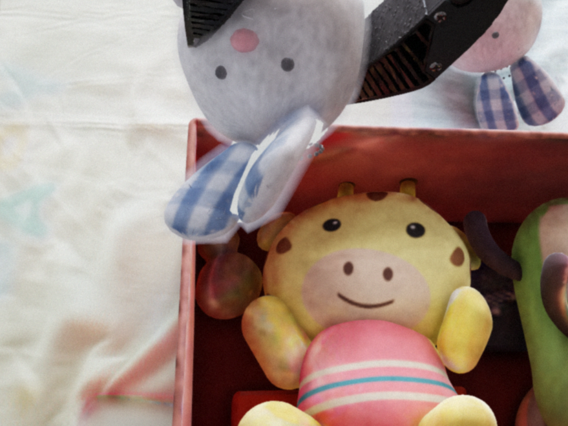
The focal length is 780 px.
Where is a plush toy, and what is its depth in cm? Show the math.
Location: (302, 41)
Edge pixels: (180, 85), (361, 89)
Apparent span = √((361 − 180)² + (89 − 85)²) = 181 px
Physical span ≈ 7.0 cm
Distance from the camera = focal length × physical span / apparent span = 780 × 7.0 / 181 = 30.2 cm
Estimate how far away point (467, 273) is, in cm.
42.6
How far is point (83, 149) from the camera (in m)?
0.510
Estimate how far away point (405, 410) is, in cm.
36.8
